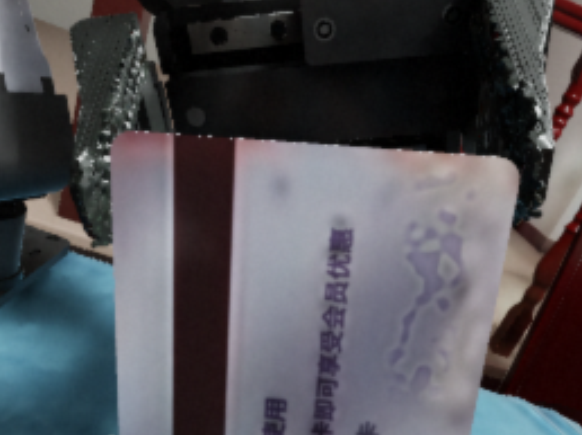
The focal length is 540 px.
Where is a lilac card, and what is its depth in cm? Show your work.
Location: (296, 388)
Edge pixels: (117, 383), (475, 408)
Span in the image = sqrt((475 - 117)^2 + (408 - 383)^2) = 359 px
Actual span: about 5.4 cm
Distance from the camera = focal length * actual span / span in the image = 540 * 5.4 / 359 = 8.1 cm
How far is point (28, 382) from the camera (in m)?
0.355
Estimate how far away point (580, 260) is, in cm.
108.4
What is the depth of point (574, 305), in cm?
113.1
